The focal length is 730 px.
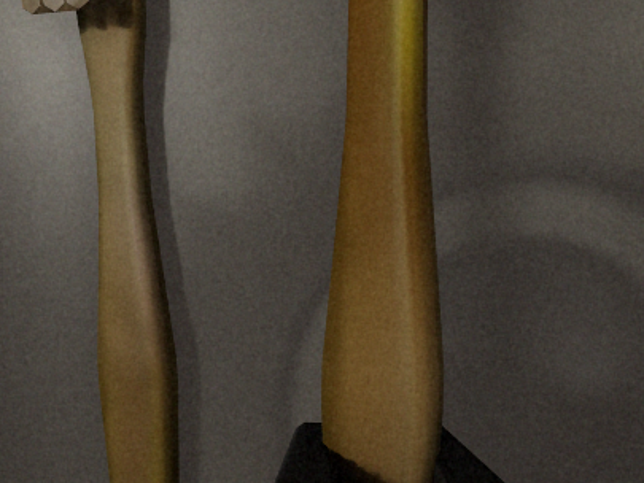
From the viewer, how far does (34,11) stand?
9.8 cm

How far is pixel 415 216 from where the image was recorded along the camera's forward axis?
0.234 ft

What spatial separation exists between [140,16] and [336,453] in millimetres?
68

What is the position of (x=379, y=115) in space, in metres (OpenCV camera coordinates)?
(0.006, -0.012, 0.071)

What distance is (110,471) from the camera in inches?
4.67

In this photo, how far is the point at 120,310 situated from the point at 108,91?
3.4 centimetres

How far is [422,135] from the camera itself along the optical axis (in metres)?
0.072

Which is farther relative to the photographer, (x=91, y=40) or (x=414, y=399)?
(x=91, y=40)

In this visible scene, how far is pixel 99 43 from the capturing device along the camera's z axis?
10.6cm

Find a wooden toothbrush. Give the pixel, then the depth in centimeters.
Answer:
[368, 307], 7.4 centimeters

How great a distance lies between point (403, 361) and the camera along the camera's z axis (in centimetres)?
7.3

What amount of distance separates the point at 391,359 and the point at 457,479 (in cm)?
1.3

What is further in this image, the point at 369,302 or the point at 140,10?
the point at 140,10

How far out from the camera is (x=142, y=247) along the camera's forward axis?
0.110 m

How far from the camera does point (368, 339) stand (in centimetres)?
7.4

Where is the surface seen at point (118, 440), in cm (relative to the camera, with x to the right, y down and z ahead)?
(-3.3, 3.3, 11.6)

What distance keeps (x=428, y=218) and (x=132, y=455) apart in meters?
0.070

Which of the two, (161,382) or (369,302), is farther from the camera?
(161,382)
